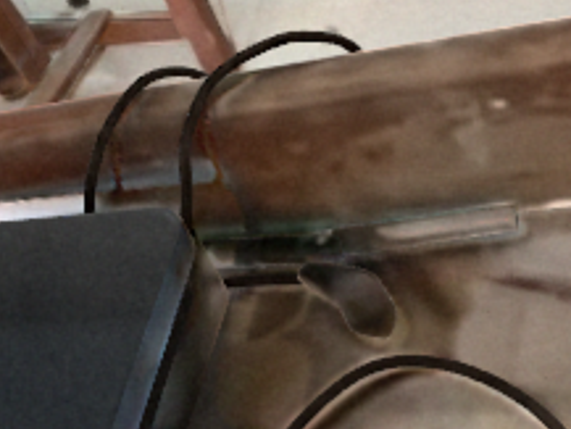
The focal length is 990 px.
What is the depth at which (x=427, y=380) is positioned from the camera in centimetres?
19.7

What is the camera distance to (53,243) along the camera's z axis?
0.650 ft

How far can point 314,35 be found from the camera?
226 millimetres

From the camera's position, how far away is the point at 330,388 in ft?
0.654

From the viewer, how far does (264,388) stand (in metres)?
0.209

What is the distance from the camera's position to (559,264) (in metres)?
0.208

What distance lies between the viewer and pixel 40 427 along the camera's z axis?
6.45 inches

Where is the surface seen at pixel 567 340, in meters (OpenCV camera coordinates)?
(0.055, 0.025, 0.194)

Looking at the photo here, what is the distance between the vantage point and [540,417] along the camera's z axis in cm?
18.0

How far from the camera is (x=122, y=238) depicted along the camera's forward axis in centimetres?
19.3

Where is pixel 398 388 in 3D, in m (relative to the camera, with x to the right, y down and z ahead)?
(0.023, 0.035, 0.198)

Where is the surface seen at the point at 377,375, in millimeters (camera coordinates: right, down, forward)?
(19, 33, 202)
